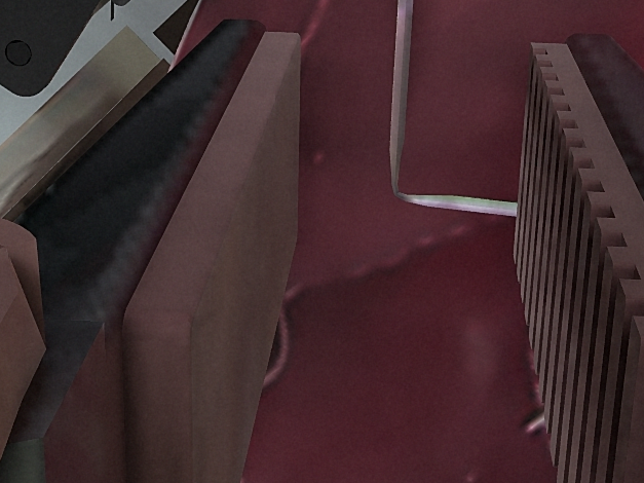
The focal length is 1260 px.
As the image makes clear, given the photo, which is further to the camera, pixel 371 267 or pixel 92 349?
pixel 371 267

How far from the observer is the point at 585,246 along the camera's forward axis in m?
0.07

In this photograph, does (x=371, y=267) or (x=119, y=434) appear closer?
(x=119, y=434)

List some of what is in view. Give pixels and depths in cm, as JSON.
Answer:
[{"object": "hex key", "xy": [398, 93], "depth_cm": 14.6}]

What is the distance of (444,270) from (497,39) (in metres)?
0.03

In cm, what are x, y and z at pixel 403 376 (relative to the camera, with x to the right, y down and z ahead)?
(1.0, 1.7, 15.8)

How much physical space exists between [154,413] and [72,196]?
0.049 feet

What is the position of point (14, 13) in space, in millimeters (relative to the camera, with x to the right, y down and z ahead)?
(-145, -107, 589)

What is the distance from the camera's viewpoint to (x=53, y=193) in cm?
6.6

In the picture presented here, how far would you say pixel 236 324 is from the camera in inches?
2.81

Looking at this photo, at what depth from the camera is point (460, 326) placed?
0.513 feet

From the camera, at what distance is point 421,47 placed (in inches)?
5.71

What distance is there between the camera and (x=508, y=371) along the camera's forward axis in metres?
0.16

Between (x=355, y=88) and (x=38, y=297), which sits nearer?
(x=38, y=297)

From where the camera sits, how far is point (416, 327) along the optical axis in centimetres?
15.6

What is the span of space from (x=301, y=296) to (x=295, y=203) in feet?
0.15

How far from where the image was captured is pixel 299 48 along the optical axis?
106mm
